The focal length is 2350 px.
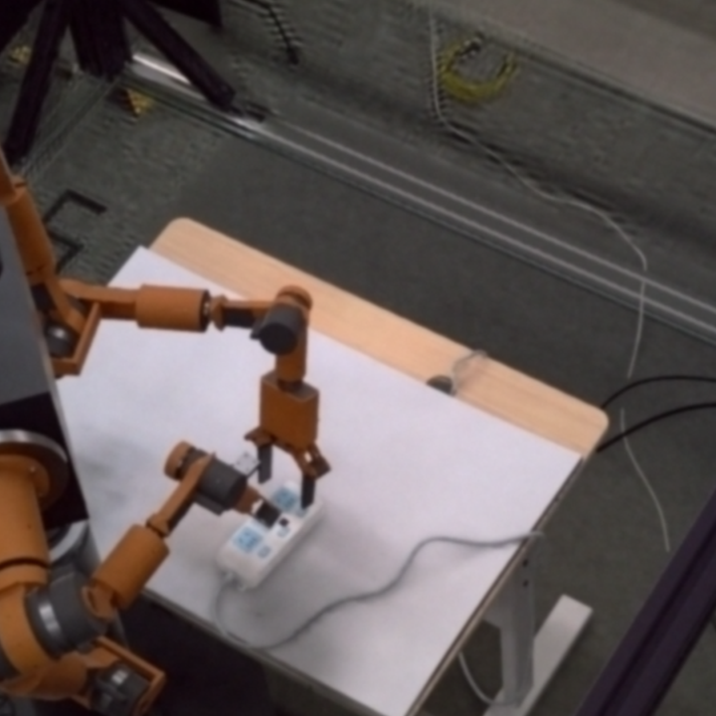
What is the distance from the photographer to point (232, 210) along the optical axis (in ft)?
15.024

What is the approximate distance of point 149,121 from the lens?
4729 millimetres

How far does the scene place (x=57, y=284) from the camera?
10.265 feet

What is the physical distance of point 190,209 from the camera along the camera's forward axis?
4.589m

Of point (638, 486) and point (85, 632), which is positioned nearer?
point (85, 632)

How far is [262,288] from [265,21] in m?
1.323

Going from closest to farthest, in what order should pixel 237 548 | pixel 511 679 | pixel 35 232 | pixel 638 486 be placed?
pixel 35 232 → pixel 237 548 → pixel 511 679 → pixel 638 486

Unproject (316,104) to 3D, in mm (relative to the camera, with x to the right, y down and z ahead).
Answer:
(-84, -510, 4724)

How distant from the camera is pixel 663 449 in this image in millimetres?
4191

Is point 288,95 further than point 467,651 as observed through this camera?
Yes

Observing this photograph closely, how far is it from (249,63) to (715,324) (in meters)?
1.139

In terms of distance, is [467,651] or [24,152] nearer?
[467,651]

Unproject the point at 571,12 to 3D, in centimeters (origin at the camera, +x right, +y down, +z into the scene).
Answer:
(43.8, -70.8, 482.0)

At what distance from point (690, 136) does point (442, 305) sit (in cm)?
62.7

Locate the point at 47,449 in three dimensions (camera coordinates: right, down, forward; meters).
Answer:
(-0.342, 0.100, 2.582)

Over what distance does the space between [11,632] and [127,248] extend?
214.5cm

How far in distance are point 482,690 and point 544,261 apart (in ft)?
2.941

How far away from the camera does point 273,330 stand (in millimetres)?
3108

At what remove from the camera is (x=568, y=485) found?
3433mm

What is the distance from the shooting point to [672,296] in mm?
4361

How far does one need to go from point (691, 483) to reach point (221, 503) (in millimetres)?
1390

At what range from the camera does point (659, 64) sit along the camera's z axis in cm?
472.1

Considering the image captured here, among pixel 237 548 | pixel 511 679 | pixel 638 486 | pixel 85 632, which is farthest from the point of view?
pixel 638 486
